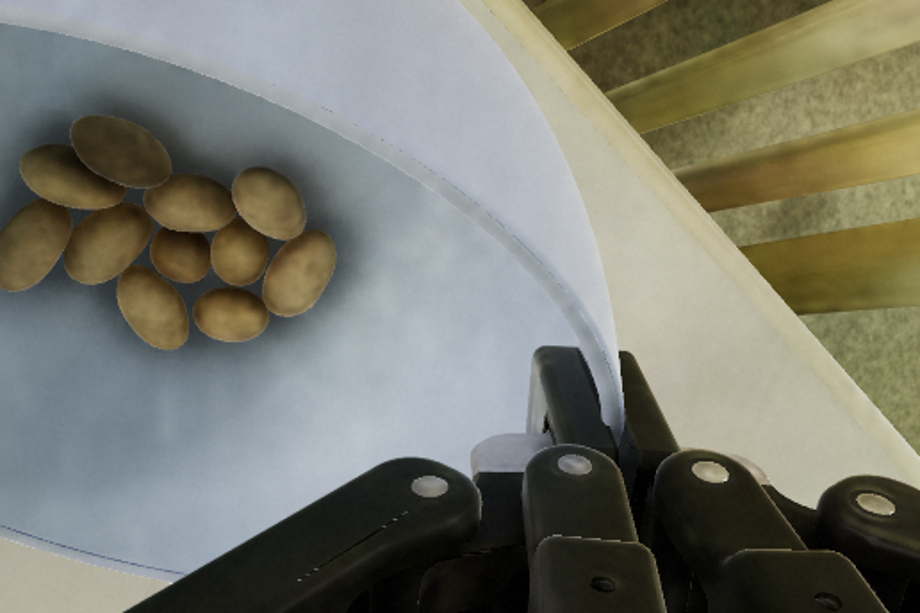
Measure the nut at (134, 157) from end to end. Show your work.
Physical size: about 2.0 cm
Edges: (71, 126), (169, 175)
Size in pixels = sqrt((169 - 71)^2 + (175 - 126)^2) = 110 px
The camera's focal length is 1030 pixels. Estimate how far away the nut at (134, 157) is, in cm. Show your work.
Depth = focal length * physical size / size in pixels = 1030 * 2.0 / 110 = 18.7 cm
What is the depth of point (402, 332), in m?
0.221
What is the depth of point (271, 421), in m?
0.230
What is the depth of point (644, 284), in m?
0.373
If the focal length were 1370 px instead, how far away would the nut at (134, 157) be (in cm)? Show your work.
Depth = focal length * physical size / size in pixels = 1370 * 2.0 / 110 = 24.9 cm
